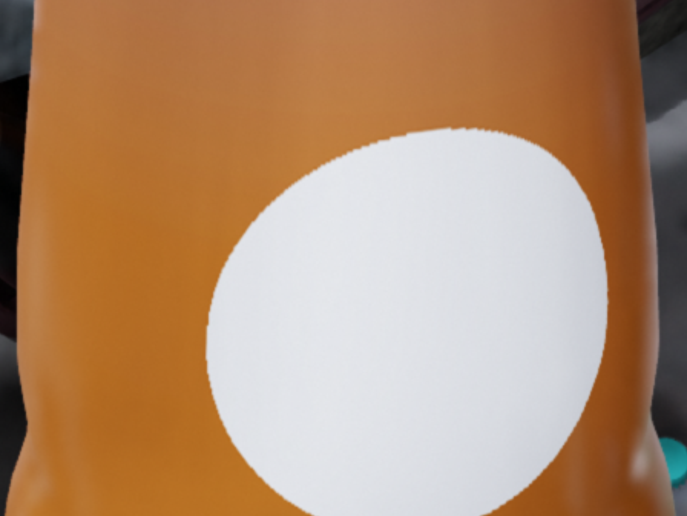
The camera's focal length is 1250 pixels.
Looking through the camera, the spot at <331, 364> is about 6.2 cm away.
Along the camera's viewing axis, the spot at <370, 395> is 6.3 cm out.
The camera depth at the spot at <552, 390> is 6.6 cm.
